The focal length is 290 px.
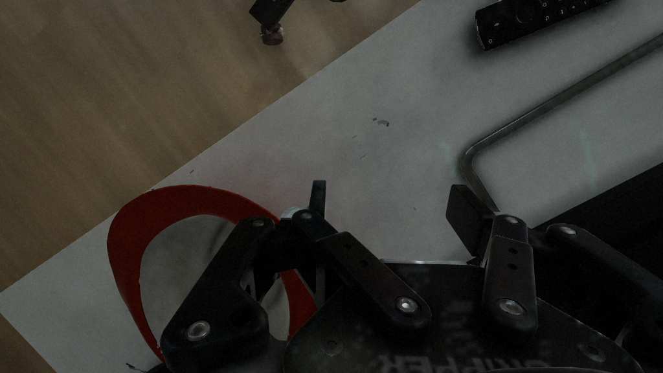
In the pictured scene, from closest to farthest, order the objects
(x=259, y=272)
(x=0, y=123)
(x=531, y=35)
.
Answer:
1. (x=259, y=272)
2. (x=531, y=35)
3. (x=0, y=123)

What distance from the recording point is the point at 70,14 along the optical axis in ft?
2.955

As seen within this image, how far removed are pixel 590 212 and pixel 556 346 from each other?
285mm

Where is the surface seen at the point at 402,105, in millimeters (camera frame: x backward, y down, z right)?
(-318, -88, 77)

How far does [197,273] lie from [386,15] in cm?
83.7

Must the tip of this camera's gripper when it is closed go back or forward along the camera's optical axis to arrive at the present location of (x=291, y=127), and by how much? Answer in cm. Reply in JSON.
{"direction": "forward", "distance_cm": 16.2}

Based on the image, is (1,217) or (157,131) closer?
(157,131)

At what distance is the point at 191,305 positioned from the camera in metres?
0.075

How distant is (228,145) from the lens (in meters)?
0.341

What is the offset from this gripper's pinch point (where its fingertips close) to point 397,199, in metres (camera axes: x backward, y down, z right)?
(-0.173, 0.012, 0.047)

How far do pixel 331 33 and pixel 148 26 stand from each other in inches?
22.19

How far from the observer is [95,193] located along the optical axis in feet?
3.396

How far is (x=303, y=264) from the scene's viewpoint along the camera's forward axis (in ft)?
0.393

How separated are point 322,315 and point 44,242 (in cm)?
149.1

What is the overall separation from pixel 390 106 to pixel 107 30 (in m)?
1.036

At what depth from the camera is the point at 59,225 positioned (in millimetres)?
1074

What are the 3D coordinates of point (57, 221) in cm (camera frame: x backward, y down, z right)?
(-107.1, 12.7, -100.7)

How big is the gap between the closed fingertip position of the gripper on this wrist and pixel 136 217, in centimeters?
21.8

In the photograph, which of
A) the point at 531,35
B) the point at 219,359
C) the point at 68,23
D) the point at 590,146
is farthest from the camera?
the point at 68,23

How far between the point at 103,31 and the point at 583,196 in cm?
124.9

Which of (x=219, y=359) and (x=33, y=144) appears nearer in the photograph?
(x=219, y=359)

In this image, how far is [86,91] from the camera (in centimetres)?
95.3

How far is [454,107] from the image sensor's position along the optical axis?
0.315 meters

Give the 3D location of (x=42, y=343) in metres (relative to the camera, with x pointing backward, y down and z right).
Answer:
(-0.428, 0.231, -0.425)

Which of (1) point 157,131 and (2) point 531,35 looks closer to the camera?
(2) point 531,35

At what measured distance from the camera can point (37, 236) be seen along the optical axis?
1091mm

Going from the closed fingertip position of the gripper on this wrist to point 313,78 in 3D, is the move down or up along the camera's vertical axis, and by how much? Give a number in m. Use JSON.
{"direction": "up", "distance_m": 0.121}
